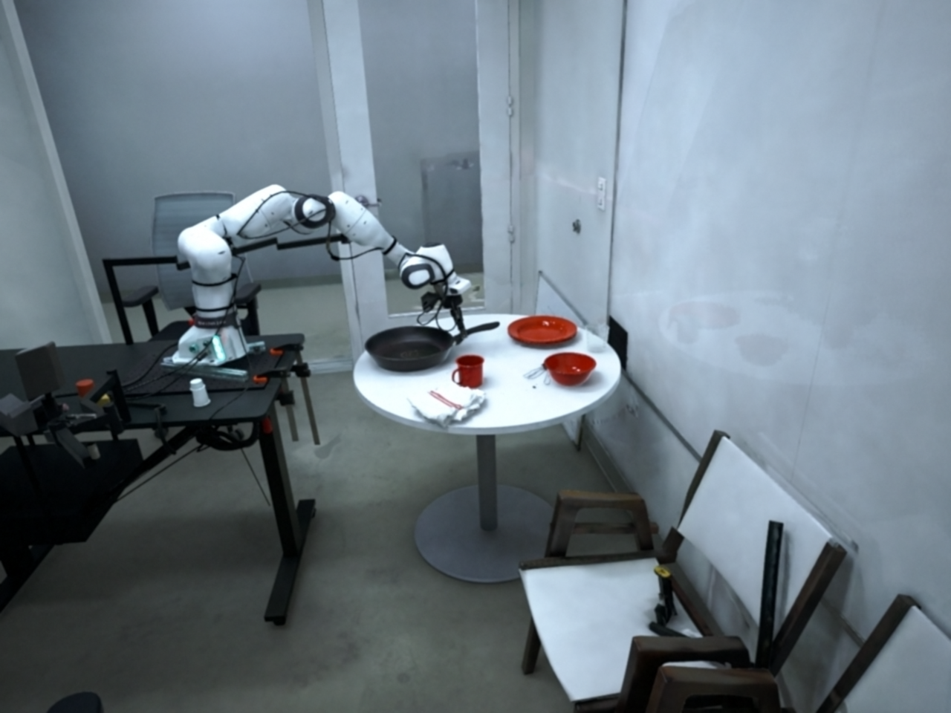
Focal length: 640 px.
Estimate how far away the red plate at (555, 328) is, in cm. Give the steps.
Actual size: about 25.7 cm
Opposite edges: (507, 329), (577, 329)
Apparent size = 577 - 507 = 70 px
Distance = focal length * actual size / apparent size = 640 * 25.7 / 70 = 235.0 cm
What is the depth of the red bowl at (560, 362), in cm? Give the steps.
Actual size: about 14.4 cm
Opposite edges: (546, 369), (593, 369)
Apparent size = 593 - 546 = 47 px
Distance = focal length * actual size / apparent size = 640 * 14.4 / 47 = 196.1 cm
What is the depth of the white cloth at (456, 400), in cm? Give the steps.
Actual size: about 17.6 cm
Opposite edges: (420, 412), (476, 394)
Apparent size = sqrt((476 - 420)^2 + (412 - 394)^2) = 59 px
Distance = focal length * actual size / apparent size = 640 * 17.6 / 59 = 190.9 cm
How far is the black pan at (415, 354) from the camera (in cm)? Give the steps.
Actual size: about 30.0 cm
Opposite edges: (364, 348), (450, 348)
Apparent size = 450 - 364 = 86 px
Distance = focal length * actual size / apparent size = 640 * 30.0 / 86 = 223.3 cm
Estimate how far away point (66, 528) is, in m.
1.957
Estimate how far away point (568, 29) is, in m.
2.768
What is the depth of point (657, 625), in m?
1.553
